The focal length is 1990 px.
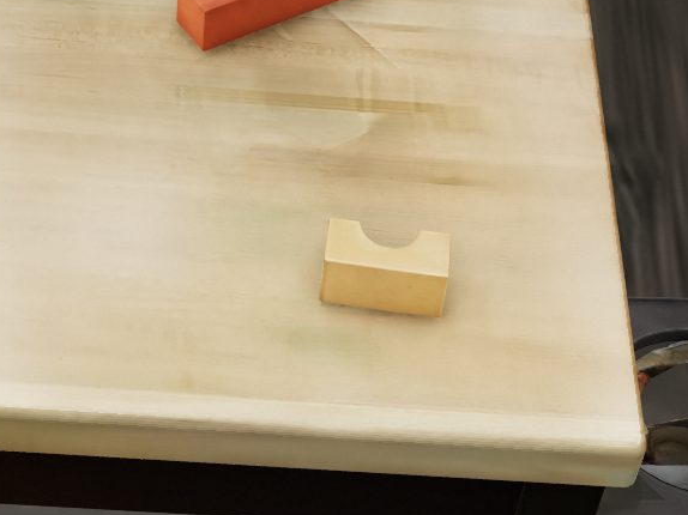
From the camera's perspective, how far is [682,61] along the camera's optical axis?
2879 millimetres

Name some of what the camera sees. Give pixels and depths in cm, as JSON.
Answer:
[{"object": "wooden arch block", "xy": [414, 267], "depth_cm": 120.3}, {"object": "long red block", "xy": [224, 16], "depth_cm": 135.5}]

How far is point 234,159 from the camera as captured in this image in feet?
4.272

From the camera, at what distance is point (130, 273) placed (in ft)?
4.026

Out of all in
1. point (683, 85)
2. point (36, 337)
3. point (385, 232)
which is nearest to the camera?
point (36, 337)

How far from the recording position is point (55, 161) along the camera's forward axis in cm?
128.5

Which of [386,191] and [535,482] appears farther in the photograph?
[386,191]

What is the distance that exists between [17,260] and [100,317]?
0.069 m

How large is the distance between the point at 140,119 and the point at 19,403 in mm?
248

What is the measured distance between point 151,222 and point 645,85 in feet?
5.532

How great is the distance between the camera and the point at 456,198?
1.299 meters

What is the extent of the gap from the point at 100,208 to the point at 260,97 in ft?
0.493

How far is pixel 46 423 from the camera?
3.786ft

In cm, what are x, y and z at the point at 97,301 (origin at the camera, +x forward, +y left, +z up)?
(121.0, 15.0, -2.7)

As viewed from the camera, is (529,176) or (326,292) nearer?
(326,292)

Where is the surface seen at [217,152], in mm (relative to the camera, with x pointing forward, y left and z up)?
(1305, 83, 69)

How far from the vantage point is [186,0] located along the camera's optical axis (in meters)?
1.358

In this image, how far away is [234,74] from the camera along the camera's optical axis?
4.451 ft
